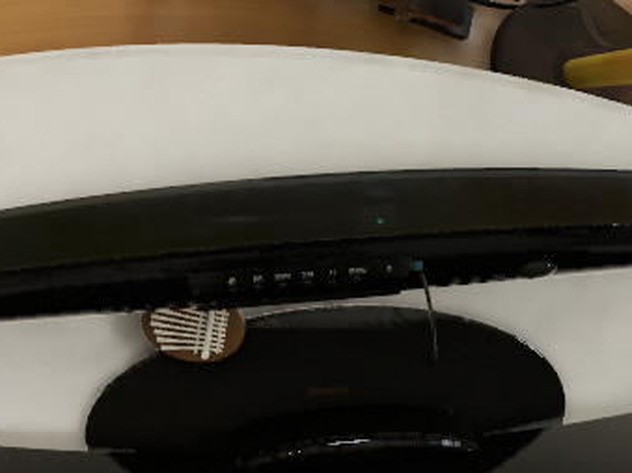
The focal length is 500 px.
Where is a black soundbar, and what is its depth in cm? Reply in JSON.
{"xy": [122, 261], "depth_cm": 25.6}
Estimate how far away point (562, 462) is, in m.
0.287
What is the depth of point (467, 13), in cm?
80.3
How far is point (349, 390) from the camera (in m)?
0.353
